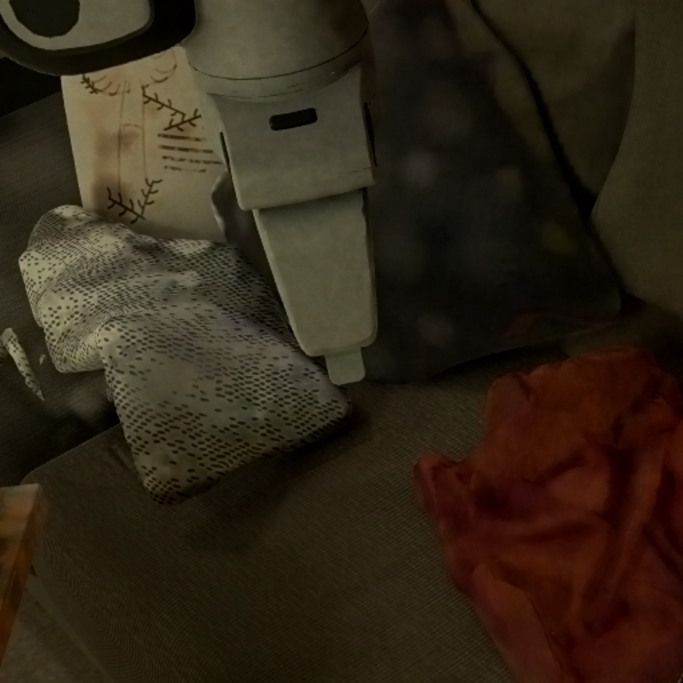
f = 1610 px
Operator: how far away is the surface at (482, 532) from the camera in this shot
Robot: 154 cm
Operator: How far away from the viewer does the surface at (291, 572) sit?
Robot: 166 cm
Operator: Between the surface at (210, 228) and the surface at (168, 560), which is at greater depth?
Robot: the surface at (210, 228)
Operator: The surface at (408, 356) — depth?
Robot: 187 cm
